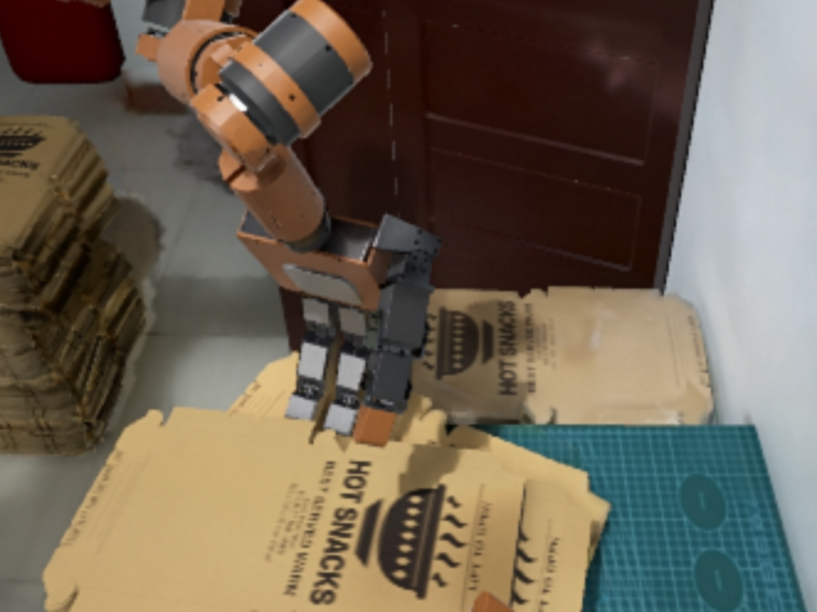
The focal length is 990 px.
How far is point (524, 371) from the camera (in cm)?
114.9
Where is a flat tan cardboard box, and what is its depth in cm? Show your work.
Position in the image: (304, 526)
Opposite edges: (79, 507), (513, 561)
Apparent span = sqrt((513 - 79)^2 + (561 - 507)^2) = 437 px
Real span ≈ 38.5 cm
Depth = focal length * real span / apparent span = 990 * 38.5 / 437 = 87.2 cm
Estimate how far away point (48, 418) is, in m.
1.818
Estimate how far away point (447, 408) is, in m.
1.119
